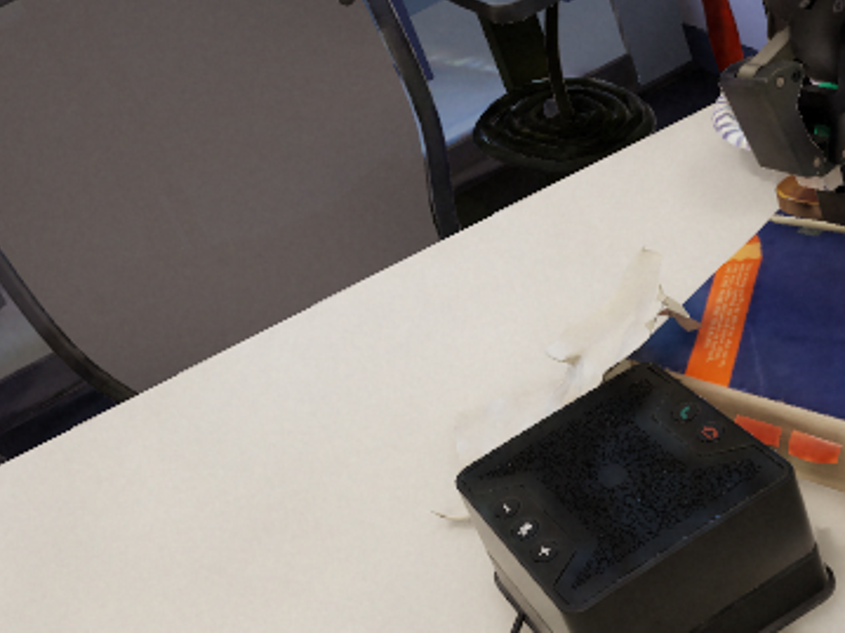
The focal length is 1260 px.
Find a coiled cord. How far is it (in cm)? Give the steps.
Location: (566, 116)
Edge pixels: (543, 15), (570, 126)
Size in the image = sqrt((570 - 543)^2 + (126 - 15)^2) = 114 px
Actual size: about 11.6 cm
Distance from the camera = focal length * actual size / size in the image = 1260 * 11.6 / 114 = 128.2 cm
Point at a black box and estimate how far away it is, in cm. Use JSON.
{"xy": [686, 554], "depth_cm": 51.6}
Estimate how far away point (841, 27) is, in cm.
55.1
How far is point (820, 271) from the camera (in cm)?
67.3
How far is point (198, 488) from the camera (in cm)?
81.1
